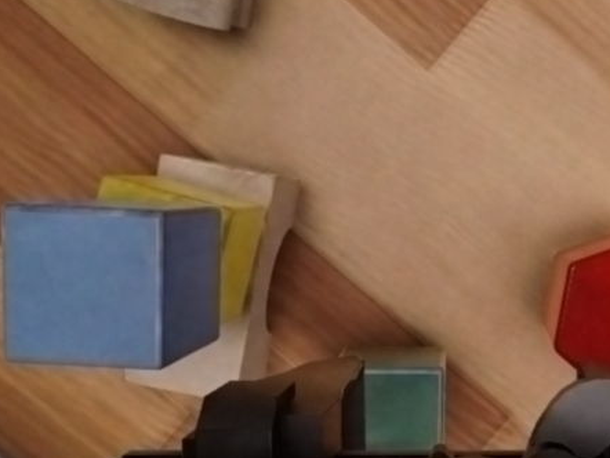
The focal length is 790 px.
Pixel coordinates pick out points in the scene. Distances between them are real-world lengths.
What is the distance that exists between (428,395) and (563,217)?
66 millimetres

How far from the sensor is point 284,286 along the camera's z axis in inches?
9.25

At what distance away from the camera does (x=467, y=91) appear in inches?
8.75

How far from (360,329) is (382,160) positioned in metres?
0.049

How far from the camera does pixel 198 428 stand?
0.107m

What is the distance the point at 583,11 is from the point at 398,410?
0.122 metres

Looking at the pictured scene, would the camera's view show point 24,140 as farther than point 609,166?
Yes

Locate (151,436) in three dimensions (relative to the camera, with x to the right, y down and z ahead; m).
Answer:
(-0.044, 0.062, 0.245)

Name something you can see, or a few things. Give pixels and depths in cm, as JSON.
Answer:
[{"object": "blue block", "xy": [89, 273], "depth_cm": 15.0}]

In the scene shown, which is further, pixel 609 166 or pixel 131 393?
pixel 131 393

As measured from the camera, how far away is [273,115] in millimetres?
233

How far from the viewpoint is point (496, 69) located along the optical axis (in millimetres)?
220

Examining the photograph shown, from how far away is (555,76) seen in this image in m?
0.217

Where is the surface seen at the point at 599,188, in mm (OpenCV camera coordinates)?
(84, -12, 216)

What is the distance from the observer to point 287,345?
23.6 centimetres

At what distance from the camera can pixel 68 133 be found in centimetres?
24.5

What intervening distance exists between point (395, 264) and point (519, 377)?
49 mm
